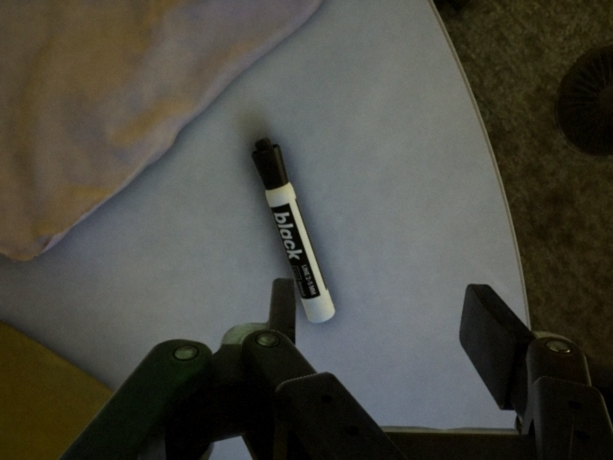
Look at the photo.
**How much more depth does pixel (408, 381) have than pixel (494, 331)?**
approx. 8.9 inches

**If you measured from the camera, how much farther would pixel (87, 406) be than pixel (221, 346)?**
approx. 7.9 inches

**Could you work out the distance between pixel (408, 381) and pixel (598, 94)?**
approx. 36.2 inches

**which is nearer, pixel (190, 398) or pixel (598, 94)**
pixel (190, 398)

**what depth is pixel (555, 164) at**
approx. 42.1 inches

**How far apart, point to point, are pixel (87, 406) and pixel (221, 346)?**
approx. 9.7 inches

